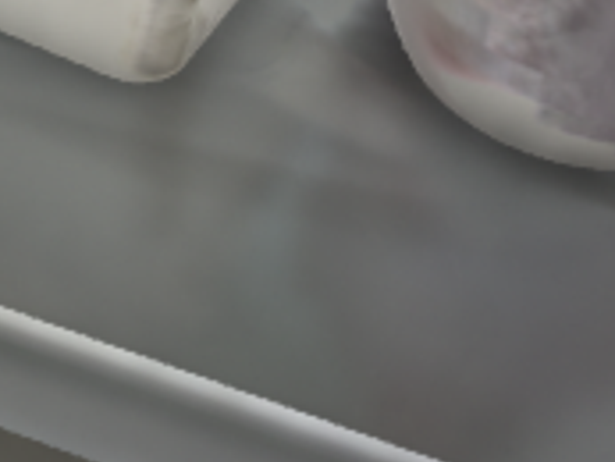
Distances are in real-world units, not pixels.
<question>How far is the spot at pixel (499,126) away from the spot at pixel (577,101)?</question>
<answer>Looks like 2.6 centimeters.</answer>
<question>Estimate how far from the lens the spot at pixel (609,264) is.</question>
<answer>It's about 39.1 centimeters away.</answer>
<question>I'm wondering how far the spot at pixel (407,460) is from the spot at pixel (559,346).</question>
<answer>I'd say 4.9 centimeters.</answer>
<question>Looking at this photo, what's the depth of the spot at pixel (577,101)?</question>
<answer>Depth: 38.3 centimeters.</answer>
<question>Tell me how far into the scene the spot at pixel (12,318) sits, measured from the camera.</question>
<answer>Maybe 35.4 centimeters.</answer>
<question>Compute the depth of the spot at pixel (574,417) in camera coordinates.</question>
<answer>The depth is 35.9 centimeters.</answer>
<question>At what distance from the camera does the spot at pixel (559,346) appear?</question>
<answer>The spot at pixel (559,346) sits about 37.2 centimeters away.</answer>
